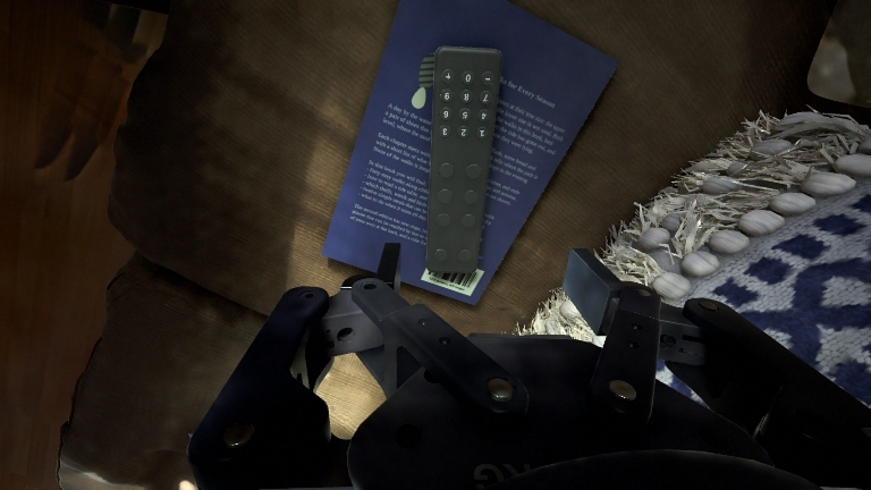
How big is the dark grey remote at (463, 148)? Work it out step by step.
Actual size: about 16.8 cm
Endpoints: (457, 273), (469, 47)
Size in the image = sqrt((469 - 457)^2 + (273 - 47)^2) = 226 px
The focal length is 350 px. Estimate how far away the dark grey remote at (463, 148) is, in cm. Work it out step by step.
Depth = focal length * actual size / size in the image = 350 * 16.8 / 226 = 26.0 cm
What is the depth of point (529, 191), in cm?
28.7
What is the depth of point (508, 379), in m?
0.074
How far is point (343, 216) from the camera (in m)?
0.293
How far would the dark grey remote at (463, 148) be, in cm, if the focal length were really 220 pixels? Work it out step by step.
Depth = focal length * actual size / size in the image = 220 * 16.8 / 226 = 16.4 cm
